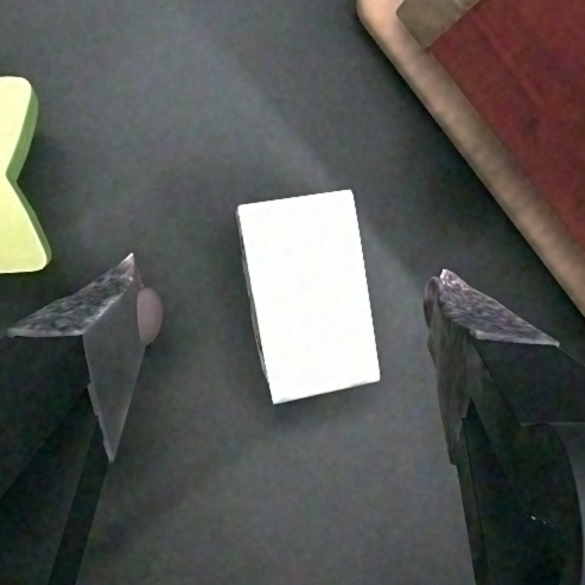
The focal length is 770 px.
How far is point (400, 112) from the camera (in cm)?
17.7
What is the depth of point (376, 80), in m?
0.176
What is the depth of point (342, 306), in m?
0.140
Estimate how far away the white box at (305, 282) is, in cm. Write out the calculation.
Physical span ≈ 3.6 cm
Edge pixels: (292, 197), (323, 393)
Span in the image = √((323 - 292)² + (393 - 197)²) = 198 px
Depth = focal length · physical span / span in the image = 770 · 3.6 / 198 = 14.0 cm
